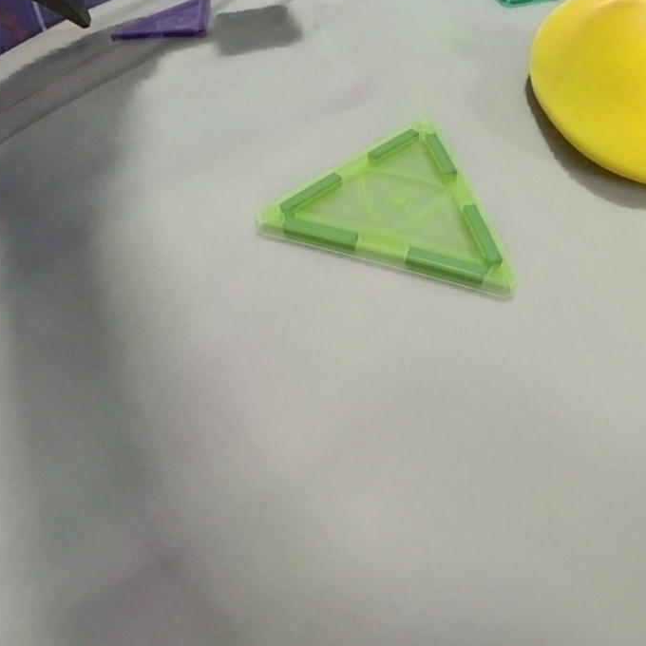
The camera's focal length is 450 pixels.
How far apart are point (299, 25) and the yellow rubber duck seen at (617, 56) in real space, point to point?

Approximately 16.4 cm.

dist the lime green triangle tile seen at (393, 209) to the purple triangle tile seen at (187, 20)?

Approximately 19.2 cm.

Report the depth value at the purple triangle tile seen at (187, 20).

Approximately 20.7 cm.

